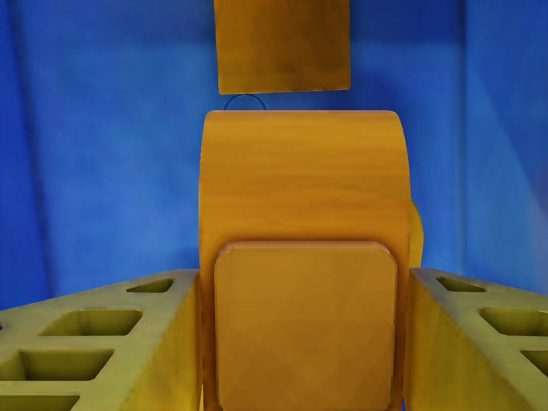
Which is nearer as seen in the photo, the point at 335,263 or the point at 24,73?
the point at 335,263

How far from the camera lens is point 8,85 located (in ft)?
0.500

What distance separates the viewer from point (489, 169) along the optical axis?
0.479 ft

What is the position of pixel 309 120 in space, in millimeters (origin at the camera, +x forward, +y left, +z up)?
(93, -6, 14)

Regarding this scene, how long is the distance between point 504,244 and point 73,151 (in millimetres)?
120

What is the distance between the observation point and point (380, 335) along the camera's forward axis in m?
0.083

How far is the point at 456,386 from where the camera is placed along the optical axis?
0.068 metres

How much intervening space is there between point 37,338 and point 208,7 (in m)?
0.116

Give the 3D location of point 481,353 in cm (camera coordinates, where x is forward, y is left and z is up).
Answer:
(6.1, -2.2, -1.6)

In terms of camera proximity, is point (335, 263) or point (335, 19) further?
point (335, 19)

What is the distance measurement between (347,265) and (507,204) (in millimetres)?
73

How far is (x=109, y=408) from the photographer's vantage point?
0.049 meters

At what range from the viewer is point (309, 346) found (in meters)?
0.084

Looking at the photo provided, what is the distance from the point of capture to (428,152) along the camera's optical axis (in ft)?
0.540

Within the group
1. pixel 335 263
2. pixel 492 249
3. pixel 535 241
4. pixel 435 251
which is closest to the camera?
pixel 335 263

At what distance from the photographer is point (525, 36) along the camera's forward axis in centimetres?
12.2

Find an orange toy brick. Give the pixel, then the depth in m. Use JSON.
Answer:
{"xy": [332, 281], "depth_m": 0.082}

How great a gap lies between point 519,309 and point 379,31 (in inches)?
4.11
